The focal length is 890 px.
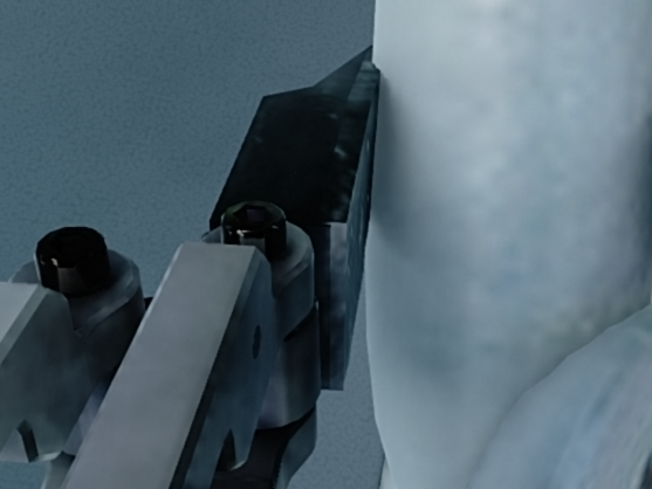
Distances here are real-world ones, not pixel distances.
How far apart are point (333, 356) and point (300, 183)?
0.057 feet

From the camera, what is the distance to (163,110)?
1.305ft

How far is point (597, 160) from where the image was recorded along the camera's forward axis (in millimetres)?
102

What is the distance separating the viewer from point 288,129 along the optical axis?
0.314ft

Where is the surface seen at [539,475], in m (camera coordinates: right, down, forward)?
(0.023, 0.026, 0.097)

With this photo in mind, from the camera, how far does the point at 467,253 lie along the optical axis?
103 millimetres

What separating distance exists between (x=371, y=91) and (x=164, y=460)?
2.58 inches

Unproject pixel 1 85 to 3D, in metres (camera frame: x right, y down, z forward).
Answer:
(-0.138, -0.068, 0.402)

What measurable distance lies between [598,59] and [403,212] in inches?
1.16

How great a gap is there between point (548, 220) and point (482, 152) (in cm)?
1.1

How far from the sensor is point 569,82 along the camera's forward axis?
100mm

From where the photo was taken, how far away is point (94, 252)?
70 mm

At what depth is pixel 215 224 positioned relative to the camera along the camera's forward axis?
8.2 centimetres

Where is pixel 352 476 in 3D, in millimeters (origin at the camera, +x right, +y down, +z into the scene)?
(11, 92, 357)

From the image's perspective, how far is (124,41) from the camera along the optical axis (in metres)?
0.406

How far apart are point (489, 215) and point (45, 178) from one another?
0.320 metres

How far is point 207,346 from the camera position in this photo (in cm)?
5.4
